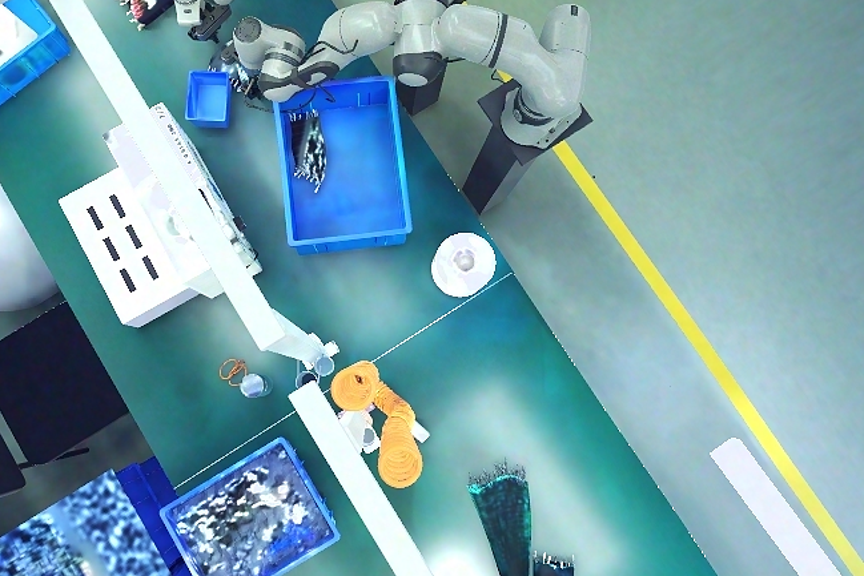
Quick check: width of the small blue bin located at (216,88)? Tell me briefly.
Just about 0.13 m.
I want to know how far the small blue bin located at (216,88) is from the white spool located at (455,270). Tell me briefly.
0.92 m or so.
How wide should I open the fingers to get around the white spool located at (455,270)? Tell me briefly.
Probably around 0.19 m.
